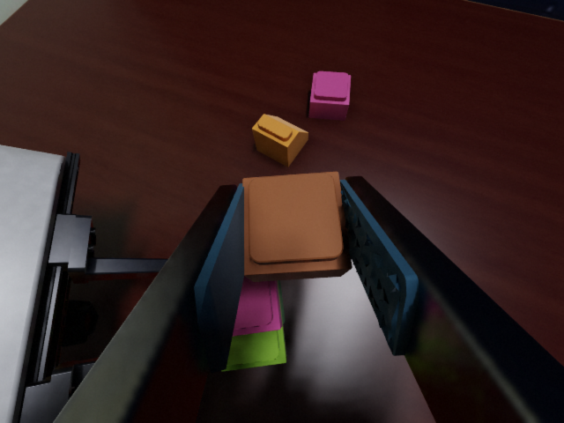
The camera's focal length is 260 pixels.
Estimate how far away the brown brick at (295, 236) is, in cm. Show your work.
True size ≈ 3.3 cm
Edges: (292, 174), (298, 279)
Apparent size = √((298 − 292)² + (279 − 174)²) = 105 px
Distance = focal length × true size / apparent size = 260 × 3.3 / 105 = 8.2 cm
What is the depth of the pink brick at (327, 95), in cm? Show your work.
True size ≈ 3.2 cm
Edges: (311, 94), (349, 97)
Apparent size = √((349 − 311)² + (97 − 94)²) = 38 px
Distance = focal length × true size / apparent size = 260 × 3.2 / 38 = 21.9 cm
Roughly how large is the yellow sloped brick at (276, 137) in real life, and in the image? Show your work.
True size ≈ 4.3 cm
Edges: (253, 125), (299, 150)
Apparent size = √((299 − 253)² + (150 − 125)²) = 52 px
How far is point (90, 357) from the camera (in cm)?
17.4
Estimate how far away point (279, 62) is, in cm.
25.8
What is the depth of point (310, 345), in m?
0.171
